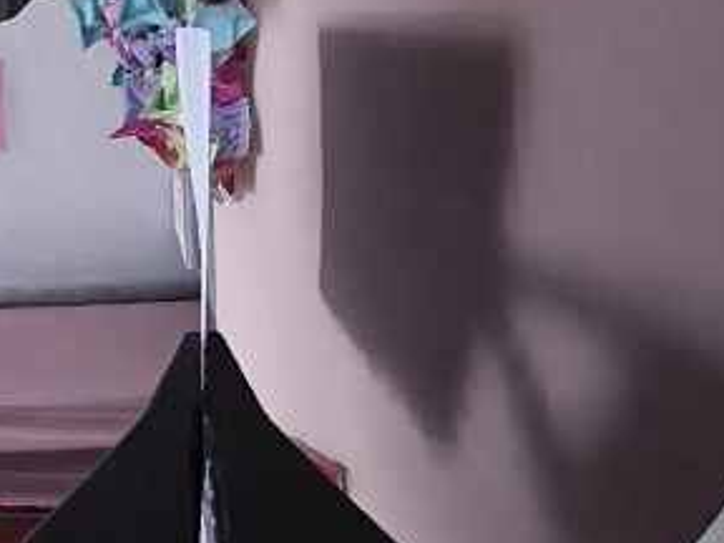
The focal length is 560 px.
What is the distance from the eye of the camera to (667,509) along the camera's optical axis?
0.325ft

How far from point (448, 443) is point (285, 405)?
0.716 ft

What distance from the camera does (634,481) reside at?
10.8 centimetres

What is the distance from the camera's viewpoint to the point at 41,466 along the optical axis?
2.379 feet

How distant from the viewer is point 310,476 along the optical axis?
2.51 inches

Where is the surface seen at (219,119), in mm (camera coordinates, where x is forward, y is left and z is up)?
(374, 99, 107)

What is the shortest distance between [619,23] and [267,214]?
0.299 metres

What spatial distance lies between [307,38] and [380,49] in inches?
3.15

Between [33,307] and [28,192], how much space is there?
0.185m

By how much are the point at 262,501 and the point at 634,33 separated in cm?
10.0

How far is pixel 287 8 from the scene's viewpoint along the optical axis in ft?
0.897

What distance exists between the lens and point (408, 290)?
199 mm

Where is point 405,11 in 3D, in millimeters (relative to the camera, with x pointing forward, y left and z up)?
(168, -17, 83)

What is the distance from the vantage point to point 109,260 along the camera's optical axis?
835 mm

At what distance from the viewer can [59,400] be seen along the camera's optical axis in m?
0.653

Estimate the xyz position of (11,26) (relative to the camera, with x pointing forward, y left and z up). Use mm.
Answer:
(608, 480, 335)

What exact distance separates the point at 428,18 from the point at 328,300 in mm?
155

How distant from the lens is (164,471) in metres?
0.061
